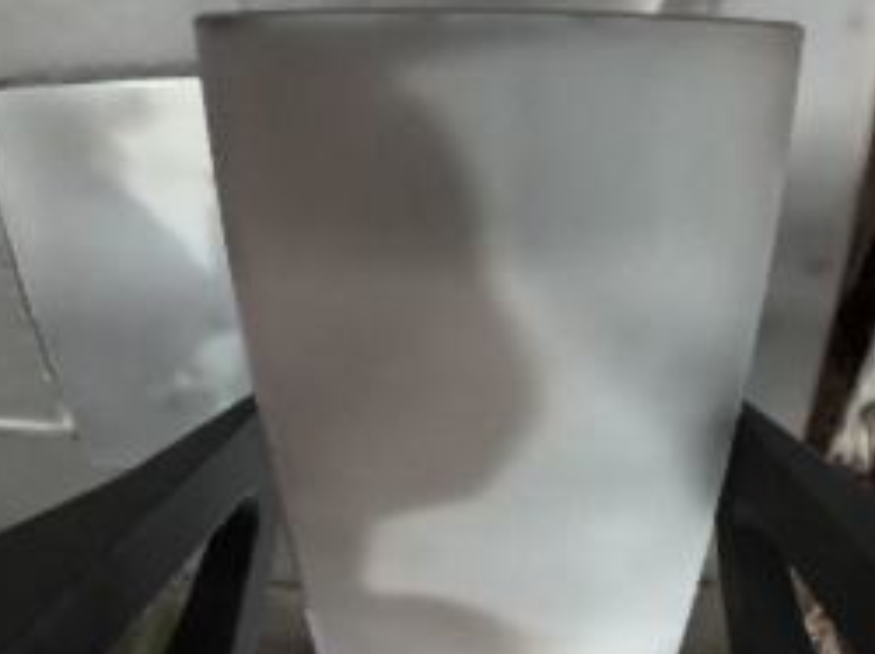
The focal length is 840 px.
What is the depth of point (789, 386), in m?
0.202
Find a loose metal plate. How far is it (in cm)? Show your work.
Position in the image: (456, 278)
Opposite edges: (245, 344), (755, 344)
Span in pixels = 755 - 245 = 510 px
Physical span ≈ 6.2 cm
Depth = focal length · physical span / span in pixels = 840 · 6.2 / 510 = 10.2 cm
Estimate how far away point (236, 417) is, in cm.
10.0
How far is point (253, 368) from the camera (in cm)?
10.2
